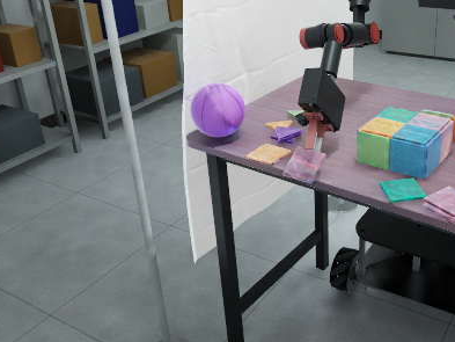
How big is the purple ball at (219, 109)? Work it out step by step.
Physical size ≈ 13.2 cm
Opposite edges: (190, 109), (245, 109)
Size in the image = 245 − 190 = 55 px
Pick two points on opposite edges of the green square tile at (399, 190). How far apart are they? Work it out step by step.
Physical size ≈ 7.6 cm
Opposite edges: (384, 192), (421, 188)
Size in the image = √((421 − 384)² + (192 − 188)²) = 37 px
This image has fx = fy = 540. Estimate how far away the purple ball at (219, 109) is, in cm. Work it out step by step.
Distance = focal length × physical size ÷ size in the image = 540 × 13.2 ÷ 55 = 129.6 cm
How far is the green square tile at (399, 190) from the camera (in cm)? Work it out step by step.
Distance = focal length × physical size ÷ size in the image = 540 × 7.6 ÷ 37 = 110.9 cm
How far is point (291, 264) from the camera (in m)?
1.81
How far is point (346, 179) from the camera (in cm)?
113.9
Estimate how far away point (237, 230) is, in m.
2.26
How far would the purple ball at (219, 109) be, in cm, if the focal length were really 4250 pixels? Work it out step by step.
Distance = focal length × physical size ÷ size in the image = 4250 × 13.2 ÷ 55 = 1020.0 cm
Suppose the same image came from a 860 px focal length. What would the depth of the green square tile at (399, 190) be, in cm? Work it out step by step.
Distance = focal length × physical size ÷ size in the image = 860 × 7.6 ÷ 37 = 176.6 cm
